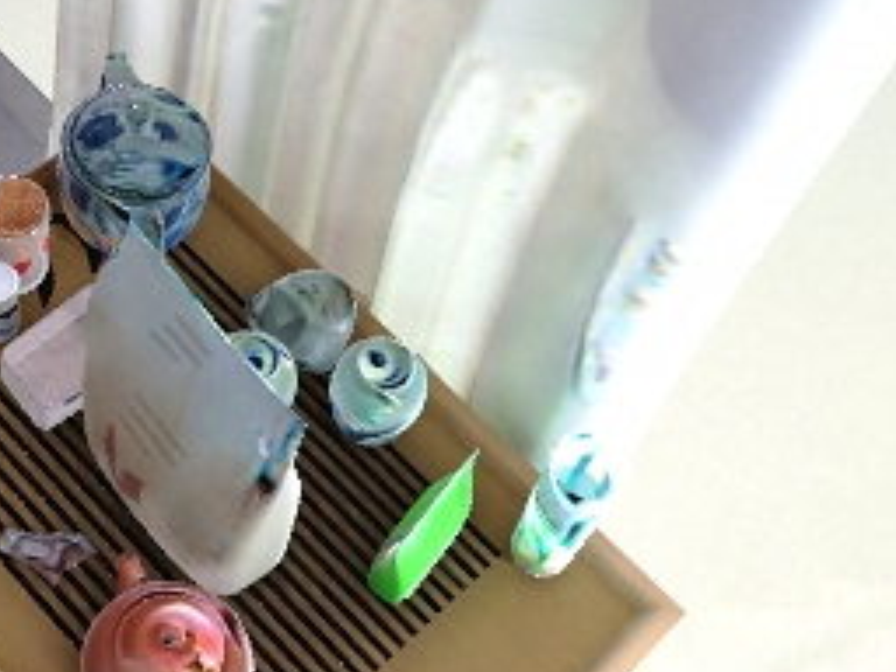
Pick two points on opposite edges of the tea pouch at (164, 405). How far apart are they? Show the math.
Actual span ≈ 16.7 cm
Edge pixels: (87, 315), (286, 547)
Span in pixels = √((286 − 87)² + (547 − 315)²) = 306 px
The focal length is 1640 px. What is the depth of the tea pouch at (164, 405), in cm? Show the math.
Distance from the camera = focal length × actual span ÷ span in pixels = 1640 × 16.7 ÷ 306 = 89.5 cm
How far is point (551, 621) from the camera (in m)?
0.921
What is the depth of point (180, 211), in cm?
97.4
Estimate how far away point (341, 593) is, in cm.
91.2
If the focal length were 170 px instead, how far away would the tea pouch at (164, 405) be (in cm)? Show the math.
Distance from the camera = focal length × actual span ÷ span in pixels = 170 × 16.7 ÷ 306 = 9.3 cm
